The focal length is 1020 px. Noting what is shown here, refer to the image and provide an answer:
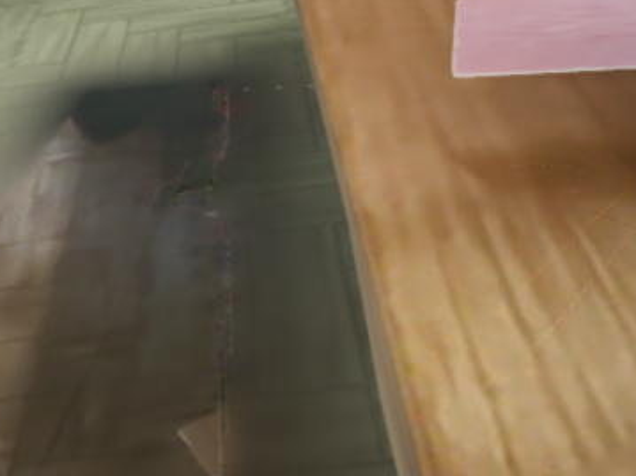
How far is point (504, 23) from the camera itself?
441 millimetres

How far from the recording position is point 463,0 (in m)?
0.472

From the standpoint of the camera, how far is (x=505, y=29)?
17.12 inches

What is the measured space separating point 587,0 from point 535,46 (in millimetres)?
57

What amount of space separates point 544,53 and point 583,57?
0.015 meters

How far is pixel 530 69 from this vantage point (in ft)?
1.292

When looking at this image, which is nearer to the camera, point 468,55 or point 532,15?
point 468,55

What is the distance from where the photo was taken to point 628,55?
0.396 meters

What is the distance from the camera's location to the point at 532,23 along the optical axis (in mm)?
437

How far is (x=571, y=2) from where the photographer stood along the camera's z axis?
1.492ft

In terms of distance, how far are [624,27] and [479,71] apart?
0.225 feet

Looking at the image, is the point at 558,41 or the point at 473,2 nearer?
the point at 558,41

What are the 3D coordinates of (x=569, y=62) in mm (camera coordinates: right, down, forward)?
(94, -66, 396)

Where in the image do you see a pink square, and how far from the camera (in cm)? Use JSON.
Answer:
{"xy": [626, 36], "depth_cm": 41.4}

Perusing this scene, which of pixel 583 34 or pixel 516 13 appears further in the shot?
pixel 516 13

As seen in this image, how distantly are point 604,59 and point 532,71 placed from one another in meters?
0.028

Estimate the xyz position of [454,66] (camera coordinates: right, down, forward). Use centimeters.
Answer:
(5.3, -6.7, 40.5)

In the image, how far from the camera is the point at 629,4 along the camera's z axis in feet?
1.460
